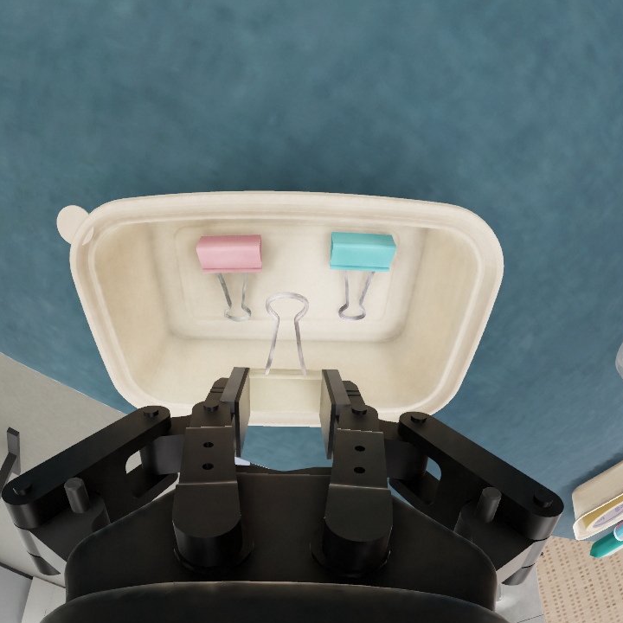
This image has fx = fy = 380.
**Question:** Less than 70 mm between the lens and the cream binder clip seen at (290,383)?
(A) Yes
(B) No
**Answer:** (B)

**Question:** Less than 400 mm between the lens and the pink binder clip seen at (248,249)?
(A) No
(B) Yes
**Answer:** (B)

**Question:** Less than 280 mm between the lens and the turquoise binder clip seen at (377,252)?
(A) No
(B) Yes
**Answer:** (B)

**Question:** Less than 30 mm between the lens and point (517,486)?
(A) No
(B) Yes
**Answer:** (A)

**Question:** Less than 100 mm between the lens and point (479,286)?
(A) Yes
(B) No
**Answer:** (B)

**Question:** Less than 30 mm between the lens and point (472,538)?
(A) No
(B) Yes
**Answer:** (A)

